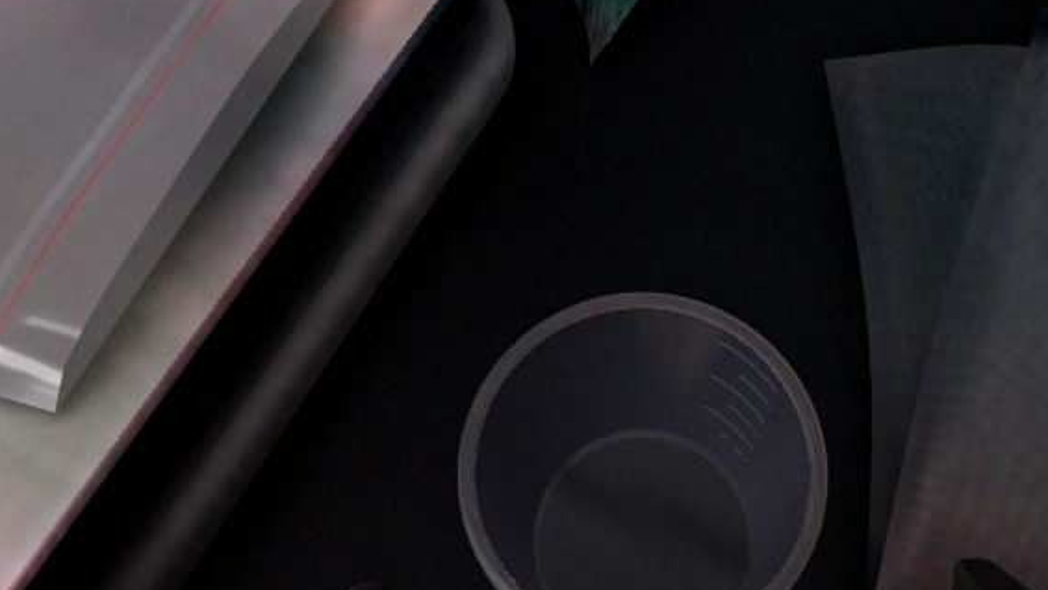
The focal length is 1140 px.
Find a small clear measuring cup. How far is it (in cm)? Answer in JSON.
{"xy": [579, 459], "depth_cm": 15.9}
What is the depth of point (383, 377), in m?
0.169
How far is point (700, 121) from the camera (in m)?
0.191
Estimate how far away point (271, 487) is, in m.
0.161
